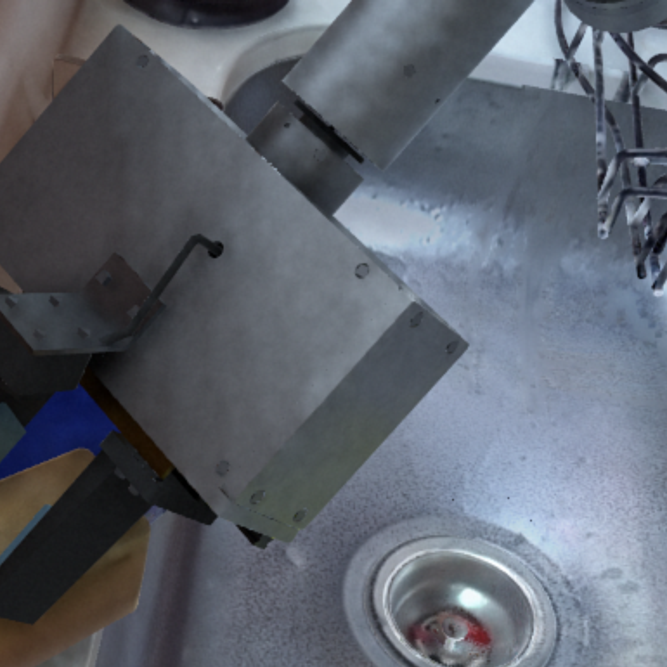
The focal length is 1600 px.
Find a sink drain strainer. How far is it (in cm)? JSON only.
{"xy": [430, 612], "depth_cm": 84.5}
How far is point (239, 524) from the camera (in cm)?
46.3
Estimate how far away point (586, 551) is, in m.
0.85
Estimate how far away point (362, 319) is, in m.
0.45
